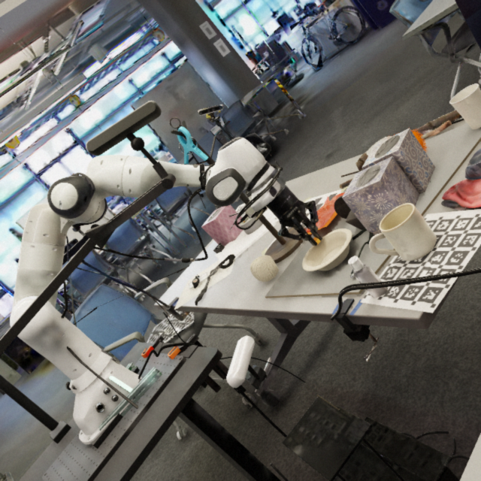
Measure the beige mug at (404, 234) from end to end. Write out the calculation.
Real size ≈ 11.8 cm
Edges: (378, 254), (425, 220)
Apparent size = √((425 - 378)² + (254 - 220)²) = 58 px
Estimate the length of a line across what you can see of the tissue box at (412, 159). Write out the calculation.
Real size ≈ 16.2 cm
Edges: (376, 144), (434, 169)
Apparent size = √((434 - 376)² + (169 - 144)²) = 63 px
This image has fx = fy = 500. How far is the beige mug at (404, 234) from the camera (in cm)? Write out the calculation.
Depth = focal length × real size / apparent size = 500 × 11.8 / 58 = 101.7 cm
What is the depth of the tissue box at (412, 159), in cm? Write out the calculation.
Depth = focal length × real size / apparent size = 500 × 16.2 / 63 = 128.6 cm
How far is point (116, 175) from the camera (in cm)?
129.5
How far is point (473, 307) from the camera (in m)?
1.946
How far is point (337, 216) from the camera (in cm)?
151.9
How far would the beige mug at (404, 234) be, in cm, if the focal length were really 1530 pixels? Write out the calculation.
Depth = focal length × real size / apparent size = 1530 × 11.8 / 58 = 311.3 cm
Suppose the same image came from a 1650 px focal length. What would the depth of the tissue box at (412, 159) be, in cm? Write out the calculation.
Depth = focal length × real size / apparent size = 1650 × 16.2 / 63 = 424.3 cm
